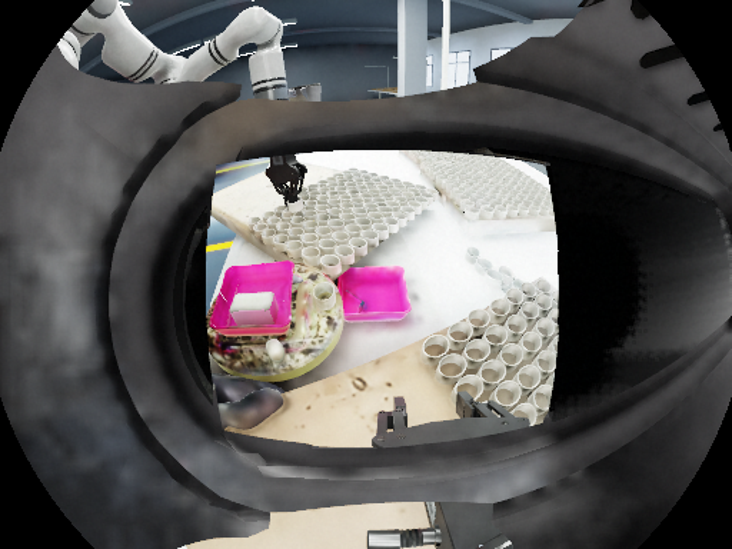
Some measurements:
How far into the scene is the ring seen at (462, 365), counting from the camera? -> 27 cm
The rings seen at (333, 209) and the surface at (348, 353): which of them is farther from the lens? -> The rings seen at (333, 209)
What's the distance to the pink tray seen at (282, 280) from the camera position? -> 36 cm
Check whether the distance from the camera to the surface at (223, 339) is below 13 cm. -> No
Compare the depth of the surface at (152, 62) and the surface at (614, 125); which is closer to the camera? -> The surface at (614, 125)
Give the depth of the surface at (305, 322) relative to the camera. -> 32 cm
